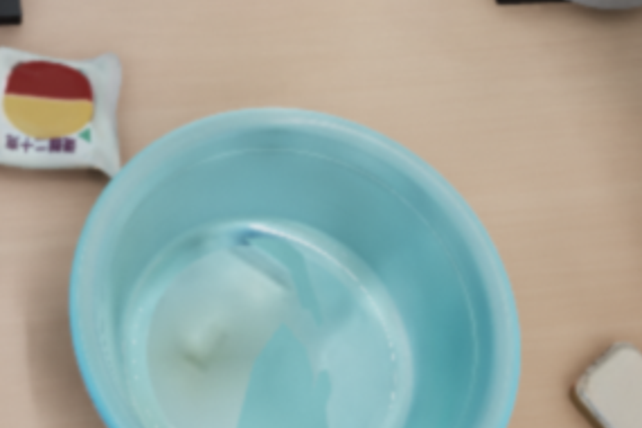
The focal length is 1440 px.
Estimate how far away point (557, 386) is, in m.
0.855
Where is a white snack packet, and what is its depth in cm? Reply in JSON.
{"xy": [48, 111], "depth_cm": 88.3}
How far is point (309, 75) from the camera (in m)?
0.945
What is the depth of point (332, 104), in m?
0.936
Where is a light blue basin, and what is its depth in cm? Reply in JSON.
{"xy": [206, 311], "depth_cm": 84.8}
